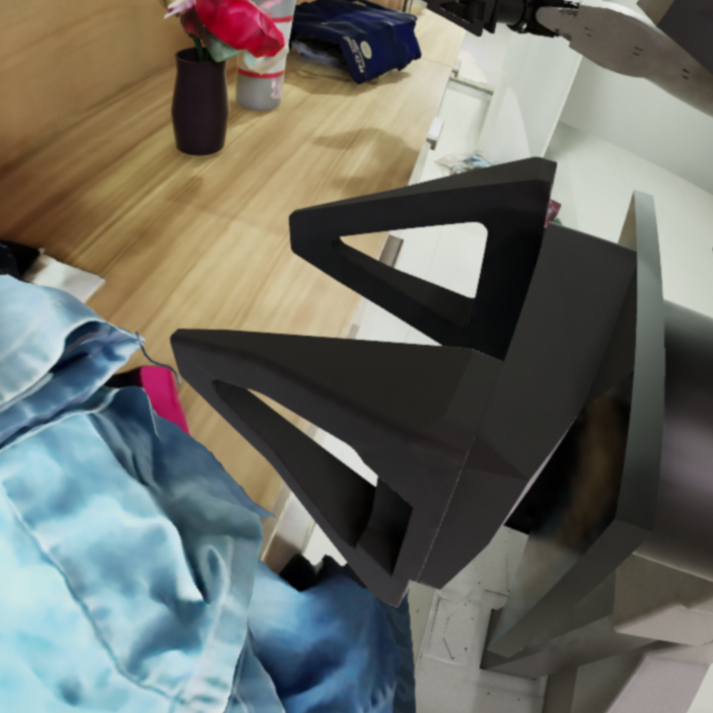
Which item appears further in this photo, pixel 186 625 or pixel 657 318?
pixel 186 625

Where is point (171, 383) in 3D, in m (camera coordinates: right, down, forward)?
(-0.130, 0.020, 0.356)

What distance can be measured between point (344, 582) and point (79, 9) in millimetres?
697

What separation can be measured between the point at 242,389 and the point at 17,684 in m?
0.14

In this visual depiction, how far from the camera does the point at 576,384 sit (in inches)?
3.23

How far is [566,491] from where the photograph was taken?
0.10 m

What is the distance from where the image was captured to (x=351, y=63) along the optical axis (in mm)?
729

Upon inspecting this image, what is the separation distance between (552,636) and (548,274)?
2.453 ft

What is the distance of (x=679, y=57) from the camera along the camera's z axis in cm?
55.6

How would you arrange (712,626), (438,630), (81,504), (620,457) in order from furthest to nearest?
(438,630)
(712,626)
(81,504)
(620,457)

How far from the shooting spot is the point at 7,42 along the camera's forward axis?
41.5cm

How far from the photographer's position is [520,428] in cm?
7.2

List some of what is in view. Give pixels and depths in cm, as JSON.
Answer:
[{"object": "navy shirt", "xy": [369, 44], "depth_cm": 74.8}]

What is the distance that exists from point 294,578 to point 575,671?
77.0cm

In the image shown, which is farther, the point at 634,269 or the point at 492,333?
the point at 492,333

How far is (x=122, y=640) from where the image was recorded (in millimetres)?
158

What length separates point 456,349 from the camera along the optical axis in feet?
0.27

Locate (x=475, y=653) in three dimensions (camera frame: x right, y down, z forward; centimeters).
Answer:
(23.5, 54.3, 85.8)
